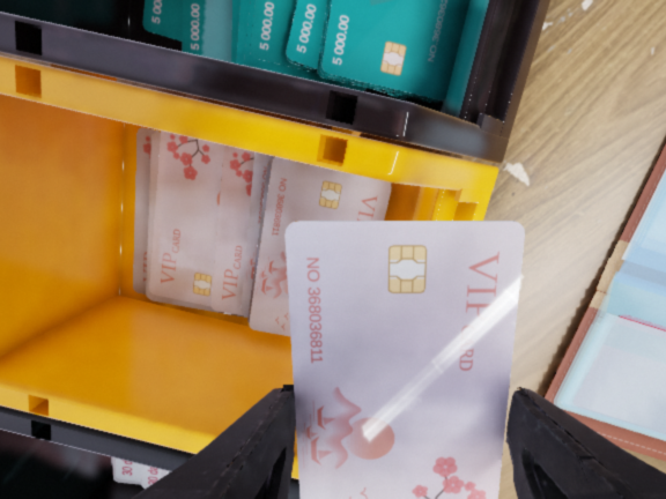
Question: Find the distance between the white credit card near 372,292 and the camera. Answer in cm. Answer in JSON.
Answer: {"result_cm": 9.0}

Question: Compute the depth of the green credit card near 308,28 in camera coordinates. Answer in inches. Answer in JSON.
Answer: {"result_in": 6.3}

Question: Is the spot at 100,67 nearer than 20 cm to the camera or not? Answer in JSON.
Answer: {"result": true}

